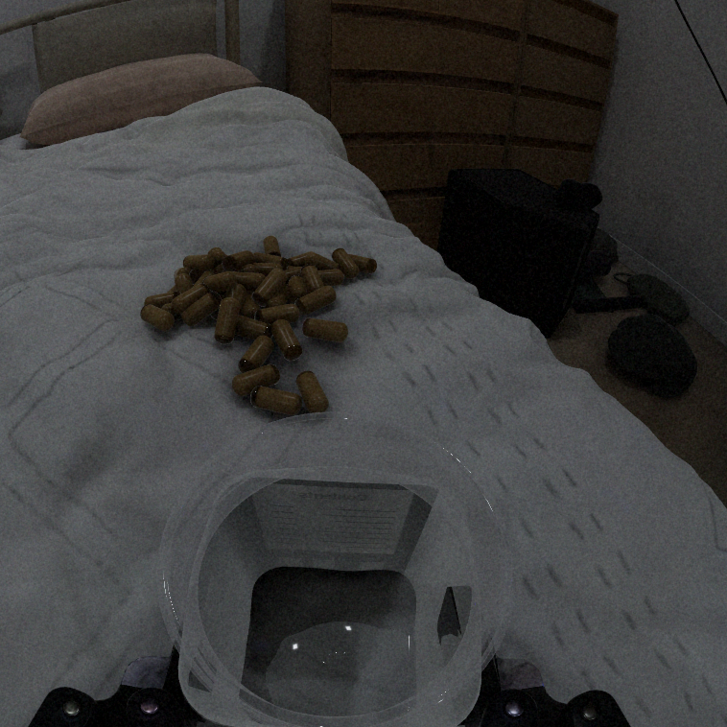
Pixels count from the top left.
<question>Given the dark green bag at column 662, row 305 and the jar at column 325, row 474, return the one farther from the camera. Reply in plain English.</question>
<answer>When the dark green bag at column 662, row 305 and the jar at column 325, row 474 are compared by camera distance, the farther is the dark green bag.</answer>
<question>How far from the spot at pixel column 92, row 359 is the dark green bag at column 662, row 305? Reply in plain English.</question>
<answer>From the dark green bag at column 662, row 305 to the spot at pixel column 92, row 359 it is 79.4 in.</answer>
<question>Compared with the spot at pixel column 332, row 170, is the spot at pixel column 533, row 102 farther from the camera? Reply YES or NO.</question>
<answer>YES</answer>
